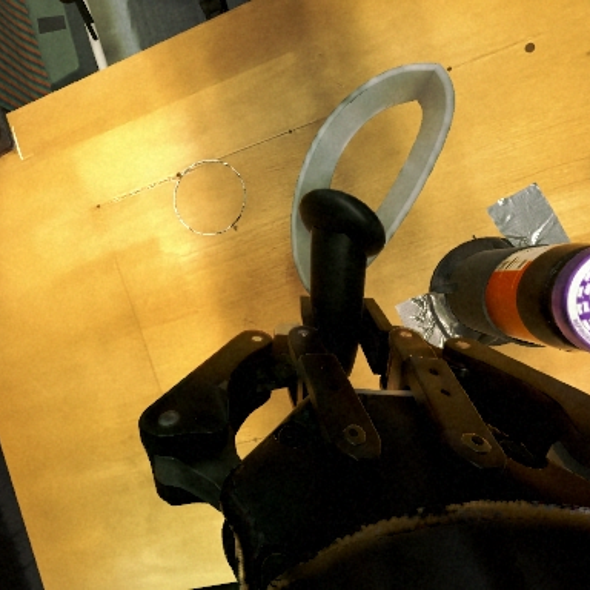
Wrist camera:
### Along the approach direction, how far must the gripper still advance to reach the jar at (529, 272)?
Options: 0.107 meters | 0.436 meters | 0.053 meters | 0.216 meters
0.053 meters

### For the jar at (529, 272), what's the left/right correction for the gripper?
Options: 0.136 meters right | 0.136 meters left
0.136 meters right

